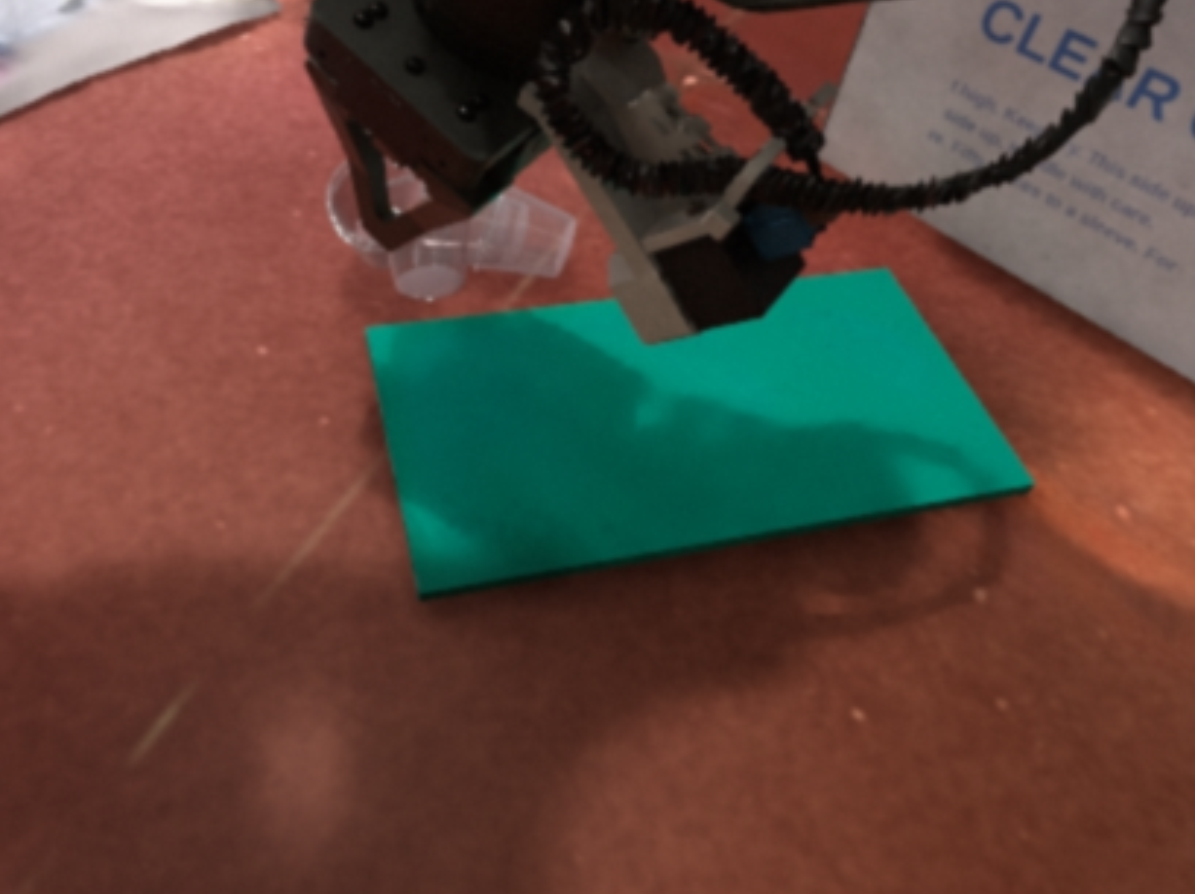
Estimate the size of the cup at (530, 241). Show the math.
Physical span ≈ 3.6 cm
Edges: (491, 227), (569, 255)
Span in pixels = √((569 − 491)² + (255 − 227)²) = 83 px
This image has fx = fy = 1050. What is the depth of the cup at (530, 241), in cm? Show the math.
Depth = focal length × physical span ÷ span in pixels = 1050 × 3.6 ÷ 83 = 45.5 cm
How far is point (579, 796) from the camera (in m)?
0.32
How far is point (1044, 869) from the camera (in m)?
0.31
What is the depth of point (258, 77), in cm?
55.0
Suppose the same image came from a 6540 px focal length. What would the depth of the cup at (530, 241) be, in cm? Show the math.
Depth = focal length × physical span ÷ span in pixels = 6540 × 3.6 ÷ 83 = 283.7 cm
